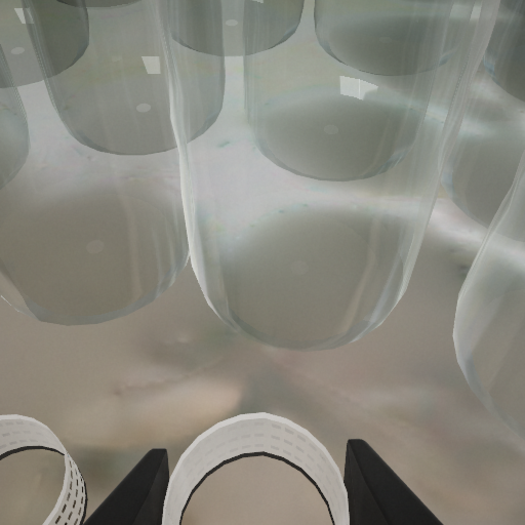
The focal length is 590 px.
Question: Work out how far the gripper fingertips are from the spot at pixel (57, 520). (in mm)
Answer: About 52 mm

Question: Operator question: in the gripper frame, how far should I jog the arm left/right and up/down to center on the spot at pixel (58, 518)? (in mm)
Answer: Left by 44 mm; down by 25 mm

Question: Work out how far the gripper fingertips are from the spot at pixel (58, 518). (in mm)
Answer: About 52 mm

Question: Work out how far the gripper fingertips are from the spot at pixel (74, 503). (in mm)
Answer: About 54 mm

